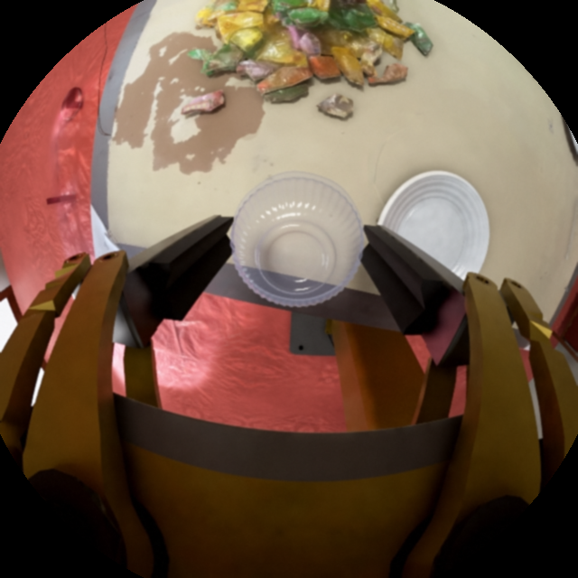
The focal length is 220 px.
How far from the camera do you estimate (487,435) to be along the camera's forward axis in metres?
0.011

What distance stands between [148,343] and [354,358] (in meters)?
0.457

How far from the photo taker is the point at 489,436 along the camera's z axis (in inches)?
0.44

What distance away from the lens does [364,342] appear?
0.482 metres

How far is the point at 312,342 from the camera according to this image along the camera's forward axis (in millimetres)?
821

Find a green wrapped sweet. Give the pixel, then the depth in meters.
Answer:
[222, 60], 0.097 meters

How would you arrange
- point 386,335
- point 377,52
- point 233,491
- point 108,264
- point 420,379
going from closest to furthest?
point 233,491
point 108,264
point 377,52
point 420,379
point 386,335

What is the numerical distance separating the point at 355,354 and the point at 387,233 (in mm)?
410

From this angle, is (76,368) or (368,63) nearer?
(76,368)

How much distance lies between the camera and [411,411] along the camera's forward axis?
312 mm

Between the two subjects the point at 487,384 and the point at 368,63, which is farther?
the point at 368,63

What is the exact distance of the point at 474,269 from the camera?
0.553ft

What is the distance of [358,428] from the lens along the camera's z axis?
1.156 ft

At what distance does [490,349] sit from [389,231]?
8.9 cm

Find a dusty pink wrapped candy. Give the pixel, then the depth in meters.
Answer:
[396,73], 0.099 meters

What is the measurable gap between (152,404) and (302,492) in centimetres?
4.3

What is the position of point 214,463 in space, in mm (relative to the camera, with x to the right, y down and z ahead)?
(-7, 15, 15)

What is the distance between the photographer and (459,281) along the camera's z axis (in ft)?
0.172

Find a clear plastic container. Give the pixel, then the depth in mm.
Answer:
(290, 233), 98 mm

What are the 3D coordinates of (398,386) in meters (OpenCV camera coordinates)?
(0.211, 0.188, 0.365)
